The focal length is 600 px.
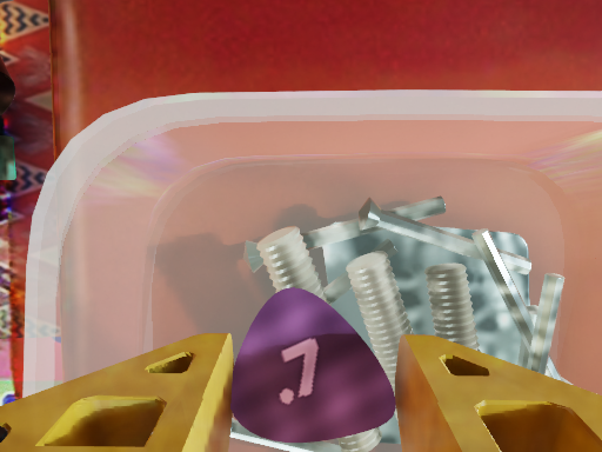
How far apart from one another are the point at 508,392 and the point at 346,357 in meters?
0.030

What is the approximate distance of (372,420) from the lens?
9.5 centimetres

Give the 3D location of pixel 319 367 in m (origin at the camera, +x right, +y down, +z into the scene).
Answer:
(0.003, 0.023, 0.096)

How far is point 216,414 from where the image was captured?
0.269 ft

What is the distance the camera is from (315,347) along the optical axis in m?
0.096

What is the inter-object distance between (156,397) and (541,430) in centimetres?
4.7

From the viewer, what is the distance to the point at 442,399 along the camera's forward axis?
0.232 ft

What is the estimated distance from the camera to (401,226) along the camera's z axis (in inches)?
4.77

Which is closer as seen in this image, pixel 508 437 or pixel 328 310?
pixel 508 437

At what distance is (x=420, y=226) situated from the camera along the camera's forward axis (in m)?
0.122

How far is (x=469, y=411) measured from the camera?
0.068 metres

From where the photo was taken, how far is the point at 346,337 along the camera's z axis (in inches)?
3.79

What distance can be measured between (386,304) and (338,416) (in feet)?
0.097

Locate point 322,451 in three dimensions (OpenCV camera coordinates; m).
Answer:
(0.005, 0.049, 0.129)

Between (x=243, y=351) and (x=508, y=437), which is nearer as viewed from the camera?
(x=508, y=437)

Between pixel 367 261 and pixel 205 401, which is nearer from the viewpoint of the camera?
pixel 205 401

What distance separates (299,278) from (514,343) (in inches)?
2.03
